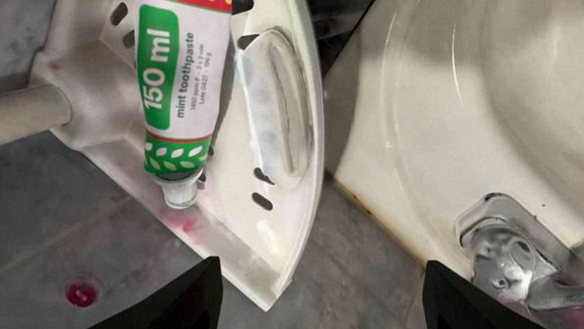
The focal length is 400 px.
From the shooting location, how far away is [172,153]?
0.22 m

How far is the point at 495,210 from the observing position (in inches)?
11.95

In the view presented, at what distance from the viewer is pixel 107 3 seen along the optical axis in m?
0.24

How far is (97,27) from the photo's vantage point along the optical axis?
249 millimetres

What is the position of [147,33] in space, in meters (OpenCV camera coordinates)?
(-0.067, -0.061, 0.191)

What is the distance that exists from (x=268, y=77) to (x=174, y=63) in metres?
0.05

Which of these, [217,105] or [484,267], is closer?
[217,105]

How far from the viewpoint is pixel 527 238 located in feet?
0.98

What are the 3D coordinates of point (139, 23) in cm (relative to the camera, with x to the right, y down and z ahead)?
(-7.0, -6.5, 19.0)

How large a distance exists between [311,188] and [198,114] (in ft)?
0.23

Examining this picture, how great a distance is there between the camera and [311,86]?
0.20m

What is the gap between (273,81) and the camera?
20.3cm

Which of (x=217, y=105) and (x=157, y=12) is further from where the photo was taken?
(x=217, y=105)

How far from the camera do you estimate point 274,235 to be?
0.842 ft

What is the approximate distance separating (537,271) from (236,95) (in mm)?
262

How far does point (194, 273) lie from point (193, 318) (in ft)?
0.03

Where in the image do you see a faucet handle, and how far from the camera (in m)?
(506, 249), 0.277 m
